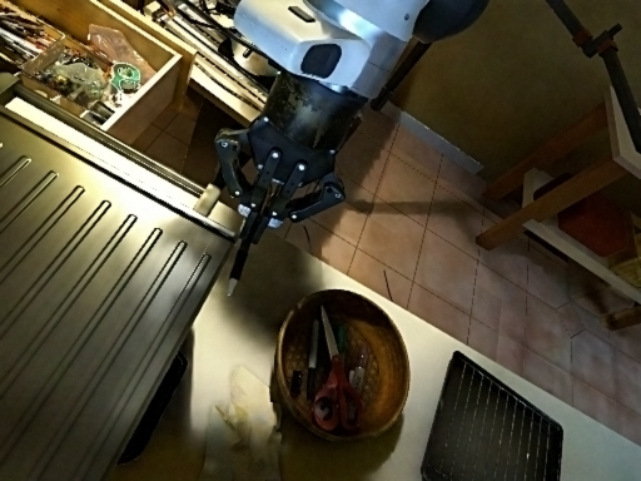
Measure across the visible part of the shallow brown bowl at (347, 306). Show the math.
Physical span ≈ 24.7 cm
Edges: (342, 289), (342, 442)
Span in pixels = 442 − 289 = 153 px
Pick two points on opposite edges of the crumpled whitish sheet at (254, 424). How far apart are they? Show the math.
Physical span ≈ 10.7 cm
Edges: (210, 423), (280, 425)
Span in pixels = √((280 − 210)² + (425 − 423)²) = 70 px
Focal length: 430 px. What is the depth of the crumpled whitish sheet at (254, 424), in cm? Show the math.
Depth = focal length × physical span / span in pixels = 430 × 10.7 / 70 = 65.7 cm
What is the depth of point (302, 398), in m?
0.69
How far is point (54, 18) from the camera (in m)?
1.03
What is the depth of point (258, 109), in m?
1.15
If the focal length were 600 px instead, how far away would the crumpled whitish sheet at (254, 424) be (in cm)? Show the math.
Depth = focal length × physical span / span in pixels = 600 × 10.7 / 70 = 91.7 cm
